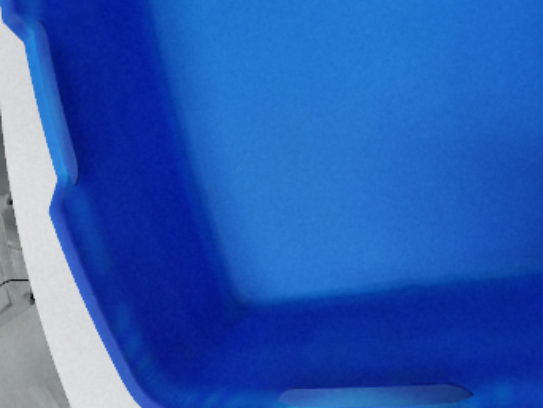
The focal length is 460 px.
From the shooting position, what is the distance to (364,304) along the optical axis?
20.6 centimetres

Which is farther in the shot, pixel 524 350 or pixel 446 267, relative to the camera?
pixel 446 267

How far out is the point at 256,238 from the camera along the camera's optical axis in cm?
23.7

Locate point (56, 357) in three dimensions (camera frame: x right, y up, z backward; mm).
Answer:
(-200, -125, -369)

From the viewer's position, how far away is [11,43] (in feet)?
0.968

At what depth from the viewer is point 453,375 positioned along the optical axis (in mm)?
144

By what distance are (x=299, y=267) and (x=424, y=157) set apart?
0.276 ft

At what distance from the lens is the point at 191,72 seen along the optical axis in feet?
0.755

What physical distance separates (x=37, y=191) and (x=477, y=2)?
304 millimetres

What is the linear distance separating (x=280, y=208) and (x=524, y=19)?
0.142 metres

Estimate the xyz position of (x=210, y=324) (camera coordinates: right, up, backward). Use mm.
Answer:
(-33, -61, -232)

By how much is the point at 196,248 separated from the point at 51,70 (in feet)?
0.377

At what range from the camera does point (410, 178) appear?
19.4cm

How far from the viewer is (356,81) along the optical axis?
0.638 feet

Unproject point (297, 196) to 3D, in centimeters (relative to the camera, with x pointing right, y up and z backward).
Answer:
(1.3, 0.4, -22.0)

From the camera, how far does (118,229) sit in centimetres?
20.6

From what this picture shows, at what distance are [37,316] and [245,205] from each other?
73.78 inches

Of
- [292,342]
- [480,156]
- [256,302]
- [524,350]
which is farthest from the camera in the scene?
[256,302]

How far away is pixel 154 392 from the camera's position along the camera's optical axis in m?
0.197

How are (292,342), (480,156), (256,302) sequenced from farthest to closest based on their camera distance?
(256,302), (292,342), (480,156)

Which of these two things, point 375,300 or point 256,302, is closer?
point 375,300

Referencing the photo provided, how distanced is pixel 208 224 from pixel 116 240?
0.182ft

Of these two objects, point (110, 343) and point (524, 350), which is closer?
point (524, 350)
